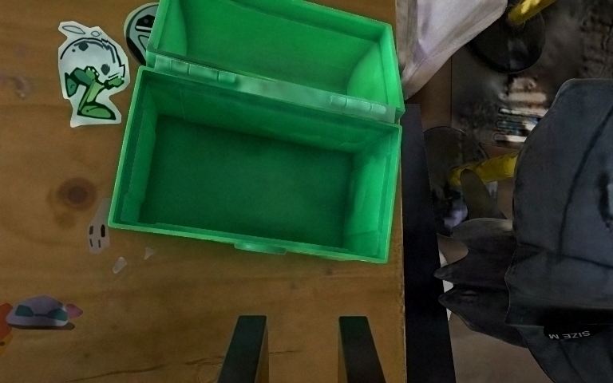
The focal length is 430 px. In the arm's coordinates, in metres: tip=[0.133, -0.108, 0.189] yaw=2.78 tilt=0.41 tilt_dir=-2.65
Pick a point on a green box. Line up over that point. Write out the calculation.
Green box: pixel (250, 128)
Going straight down, the gripper lands at: (233, 294)
Gap right in the image ≈ 0.006 m
Gap up in the image ≈ 0.100 m
Image right, in the arm's axes = (cos(yaw), sin(yaw)) = (cos(2.78), sin(2.78)) = (-0.935, 0.354)
Image up, in the arm's axes = (-sin(yaw), cos(yaw)) = (-0.354, -0.935)
Move = gap right × image right + gap up × image up = 0.006 × (-0.935, 0.354) + 0.100 × (-0.354, -0.935) = (-0.041, -0.091) m
Goal = tip + move = (0.133, -0.108) + (-0.041, -0.091) = (0.092, -0.199) m
Distance to move = √((-0.041)² + (-0.091)²) = 0.100 m
Lined up before the move (within 0.02 m)? 0.100 ≥ 0.02, so no
